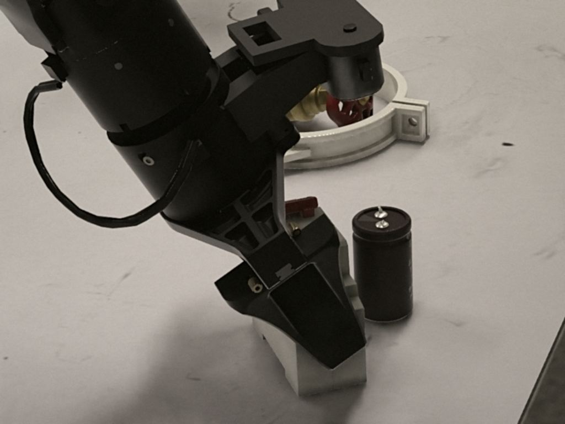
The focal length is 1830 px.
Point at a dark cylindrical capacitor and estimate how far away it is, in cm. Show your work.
Position in the image: (378, 266)
Edges: (381, 205), (384, 322)
Apparent size = √((384 − 381)² + (322 − 205)²) = 117 px
Real size ≈ 5.6 cm
Distance from the camera = focal length × real size / apparent size = 1830 × 5.6 / 117 = 87.6 cm
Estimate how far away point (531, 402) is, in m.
0.64
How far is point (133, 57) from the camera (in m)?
0.73
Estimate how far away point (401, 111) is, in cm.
104.5
